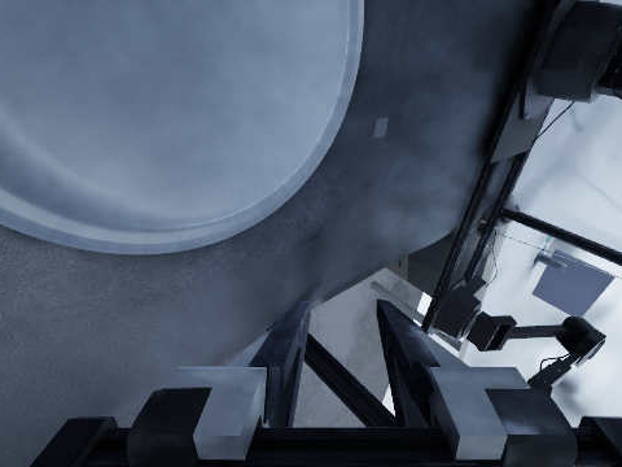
Q1. Is the surface at (184, 337) right of the gripper or left of it?
A1. left

Q2. Do you know how far the fingertips are from the surface at (377, 169) in cm? A rough figure will do.
A2. ~23 cm

Q3. What is the forward (approach-axis) distance from the jaw tips to the surface at (184, 337) in cm? A rough figure will do.
A3. ~8 cm

Q4. do i go right to grab the surface at (366, 252)?
A4. yes

Q5. Check the wrist cam and decide if the hand goes up or down to aim at the surface at (184, 337).
A5. down

Q6. From the fingertips, how far forward (along the gripper axis) is the surface at (366, 252) in cm? A rough figure will do.
A6. ~25 cm

